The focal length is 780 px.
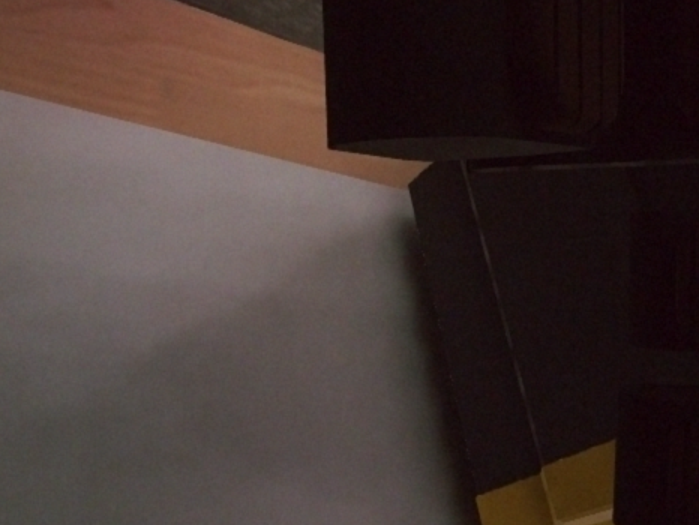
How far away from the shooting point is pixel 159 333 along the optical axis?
0.26 metres

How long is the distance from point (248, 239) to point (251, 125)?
8.0 cm

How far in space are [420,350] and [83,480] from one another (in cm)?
14.8

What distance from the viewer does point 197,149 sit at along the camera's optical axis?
12.04 inches

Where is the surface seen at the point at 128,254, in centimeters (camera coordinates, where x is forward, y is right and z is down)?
(26.7, -7.6, -0.3)

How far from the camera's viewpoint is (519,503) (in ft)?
0.85

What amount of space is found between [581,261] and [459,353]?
0.227ft

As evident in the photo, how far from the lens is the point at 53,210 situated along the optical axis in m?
0.26

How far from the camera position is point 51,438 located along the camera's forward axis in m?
0.22

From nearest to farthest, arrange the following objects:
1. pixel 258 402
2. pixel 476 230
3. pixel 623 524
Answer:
pixel 623 524, pixel 258 402, pixel 476 230

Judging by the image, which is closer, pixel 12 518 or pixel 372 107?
pixel 372 107

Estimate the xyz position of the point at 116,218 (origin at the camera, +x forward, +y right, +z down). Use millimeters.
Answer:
(271, -81, -15)

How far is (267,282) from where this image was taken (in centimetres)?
29.5

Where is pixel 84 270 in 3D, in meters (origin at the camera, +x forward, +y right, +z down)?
(0.255, -0.087, 0.003)

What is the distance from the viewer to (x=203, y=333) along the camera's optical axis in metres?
0.27

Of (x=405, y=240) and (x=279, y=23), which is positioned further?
(x=279, y=23)

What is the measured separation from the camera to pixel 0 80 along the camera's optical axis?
29.4 cm

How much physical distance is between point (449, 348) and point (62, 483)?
0.483ft

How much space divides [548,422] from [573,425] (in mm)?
10

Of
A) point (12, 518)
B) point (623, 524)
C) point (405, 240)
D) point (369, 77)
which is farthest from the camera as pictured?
point (405, 240)

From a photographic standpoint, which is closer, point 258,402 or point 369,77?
point 369,77

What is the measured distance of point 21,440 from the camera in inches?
8.64

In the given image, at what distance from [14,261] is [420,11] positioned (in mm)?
228
